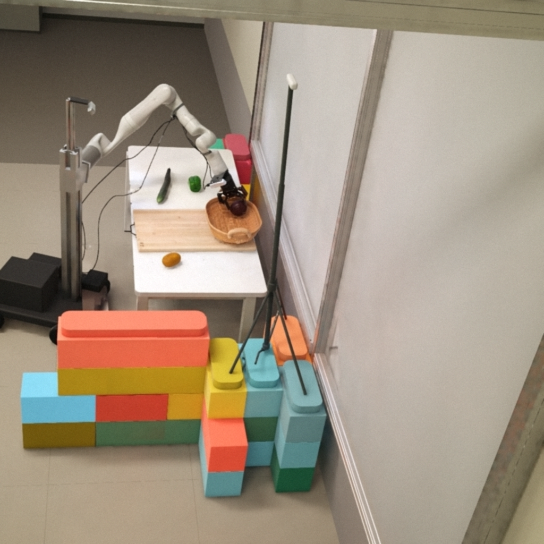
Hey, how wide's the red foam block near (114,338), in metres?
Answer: 0.23
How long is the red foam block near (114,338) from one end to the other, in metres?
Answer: 0.61
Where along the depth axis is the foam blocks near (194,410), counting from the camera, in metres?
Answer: 3.75
